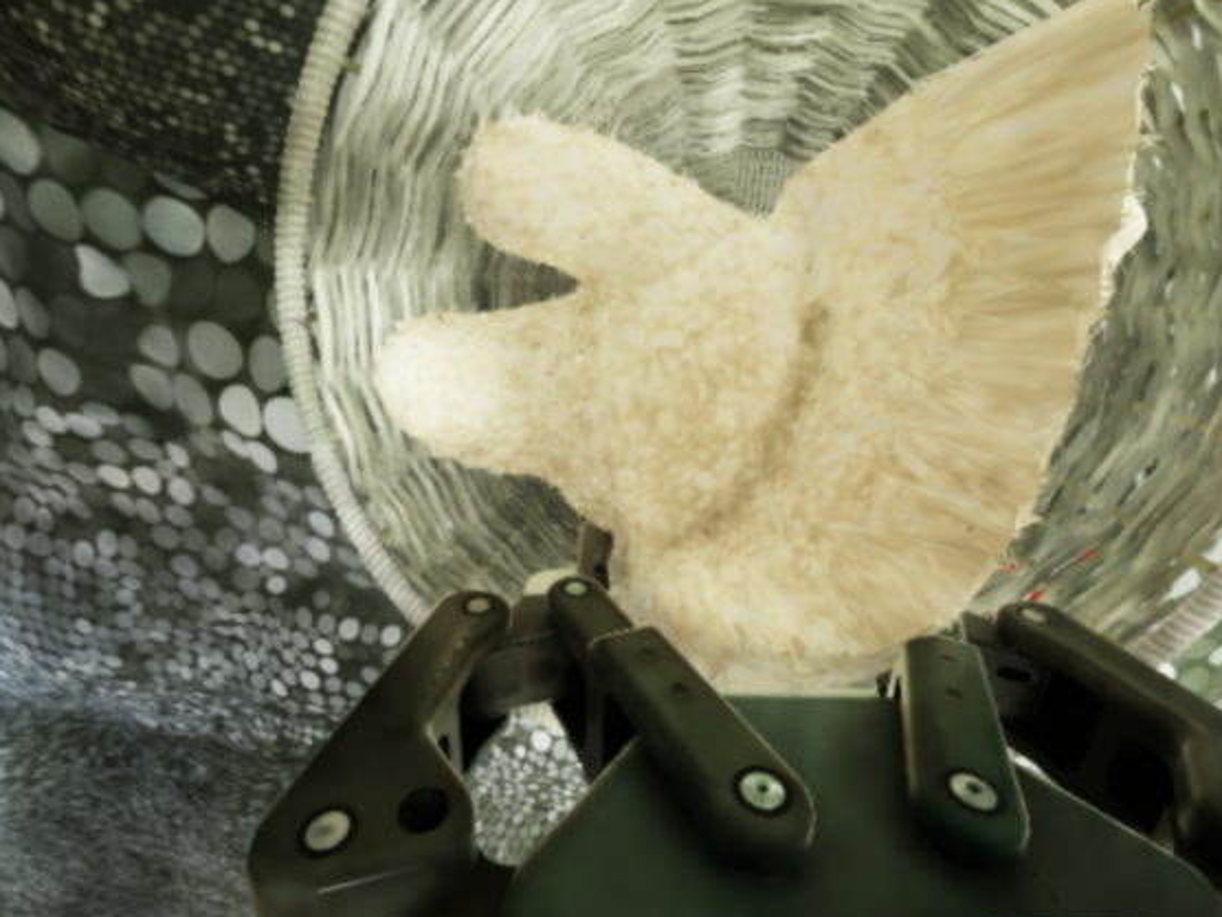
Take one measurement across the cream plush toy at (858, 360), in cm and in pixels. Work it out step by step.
Actual span: about 13.7 cm
Edge pixels: (433, 453), (1103, 308)
Apparent span = sqrt((1103 - 433)^2 + (453 - 308)^2) = 686 px
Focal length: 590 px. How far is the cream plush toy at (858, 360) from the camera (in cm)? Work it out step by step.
Depth = focal length * actual span / apparent span = 590 * 13.7 / 686 = 11.8 cm
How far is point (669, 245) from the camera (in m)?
0.13
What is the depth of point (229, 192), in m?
0.35
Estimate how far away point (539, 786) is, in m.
0.63
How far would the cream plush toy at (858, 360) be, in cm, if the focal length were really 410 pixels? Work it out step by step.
Depth = focal length * actual span / apparent span = 410 * 13.7 / 686 = 8.2 cm
